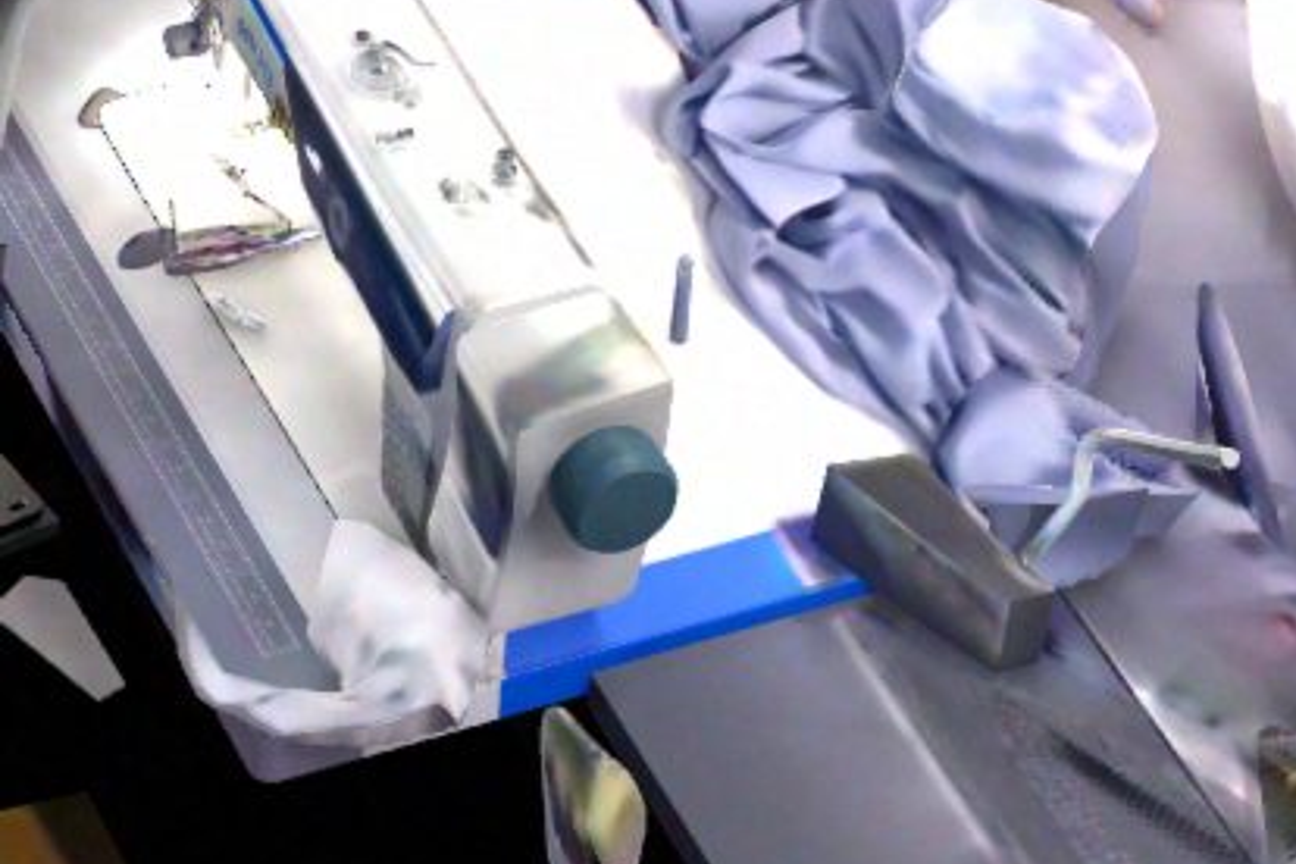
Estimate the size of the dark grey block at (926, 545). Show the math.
Physical size ≈ 17.6 cm
Endpoints: (826, 467), (1045, 638)
Apparent size = √((1045 − 826)² + (638 − 467)²) = 278 px
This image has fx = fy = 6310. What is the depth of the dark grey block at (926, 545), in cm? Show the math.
Distance from the camera = focal length × physical size / apparent size = 6310 × 17.6 / 278 = 399.5 cm
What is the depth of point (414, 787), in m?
4.79
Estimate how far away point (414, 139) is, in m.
4.01
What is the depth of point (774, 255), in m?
4.26
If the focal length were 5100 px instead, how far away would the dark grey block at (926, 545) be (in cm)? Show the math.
Distance from the camera = focal length × physical size / apparent size = 5100 × 17.6 / 278 = 322.9 cm
